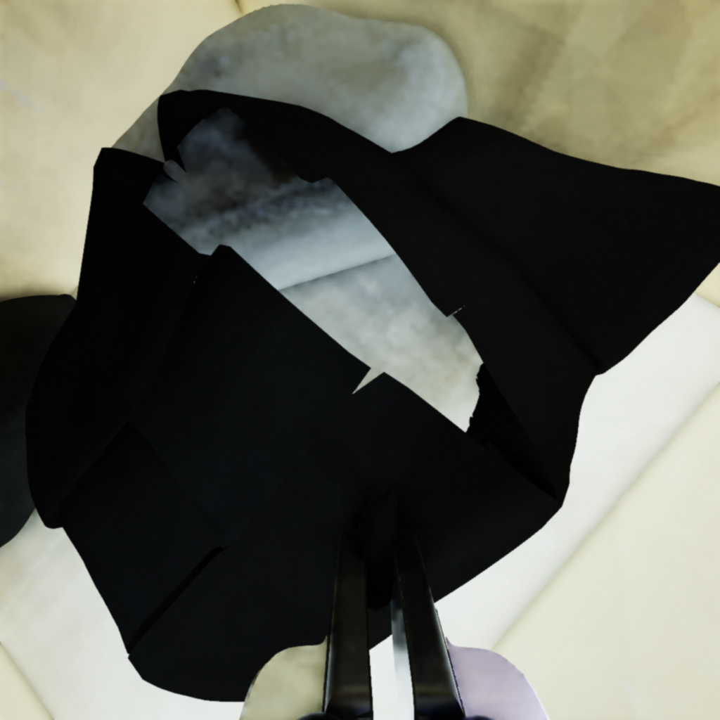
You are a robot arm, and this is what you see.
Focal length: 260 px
The black cloth located at x=230, y=391 farther than the spot at pixel x=356, y=655 by (cm)?
Answer: About 4.5 cm further away.
am i right that the spot at pixel x=190, y=634 is further from camera than the spot at pixel x=268, y=214
Answer: No
How far does the camera sit from the spot at pixel x=7, y=351 (cm)?
Answer: Maybe 18.7 cm.
What is the distance between the camera and the spot at pixel x=548, y=345 (cm)?
Answer: About 10.2 cm from the camera.
